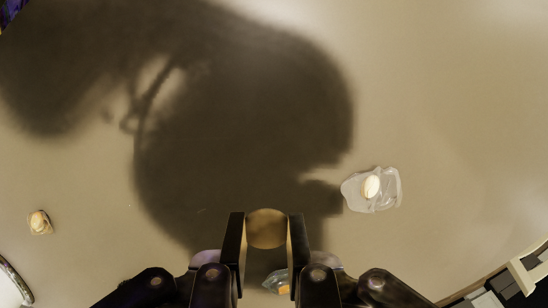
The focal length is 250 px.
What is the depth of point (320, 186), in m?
0.242
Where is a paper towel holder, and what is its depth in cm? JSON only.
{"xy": [28, 297], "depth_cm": 34.2}
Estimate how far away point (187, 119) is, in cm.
21.7
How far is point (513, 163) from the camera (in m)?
0.233
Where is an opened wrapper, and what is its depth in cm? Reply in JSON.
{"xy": [358, 182], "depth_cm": 22.6}
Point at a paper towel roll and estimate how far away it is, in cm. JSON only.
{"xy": [19, 298], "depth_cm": 31.9}
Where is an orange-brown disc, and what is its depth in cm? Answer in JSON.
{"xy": [269, 227], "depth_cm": 11.6}
